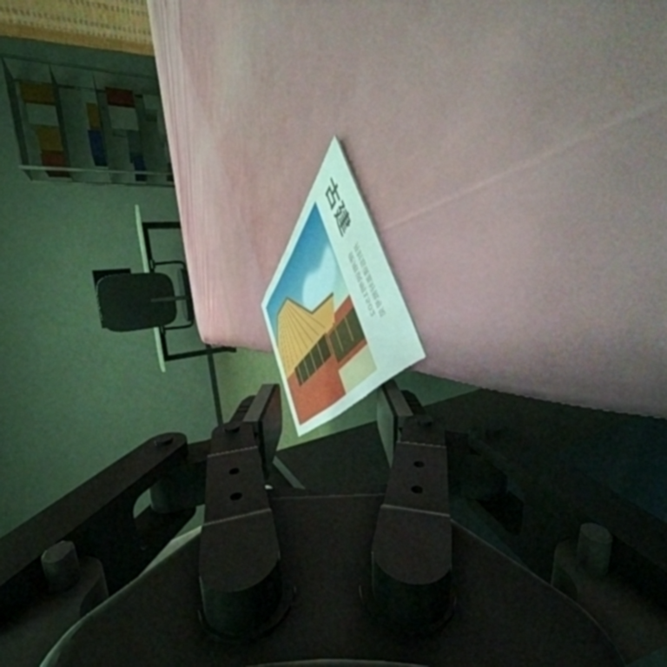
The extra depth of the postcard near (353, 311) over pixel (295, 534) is 7.5 cm.
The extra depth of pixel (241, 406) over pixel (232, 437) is 3.3 cm.
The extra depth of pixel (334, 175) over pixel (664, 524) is 7.3 cm.
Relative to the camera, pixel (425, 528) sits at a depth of 6.1 cm.
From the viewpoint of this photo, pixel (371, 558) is 6.5 cm away.
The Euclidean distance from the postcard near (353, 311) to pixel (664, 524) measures 10.4 cm.
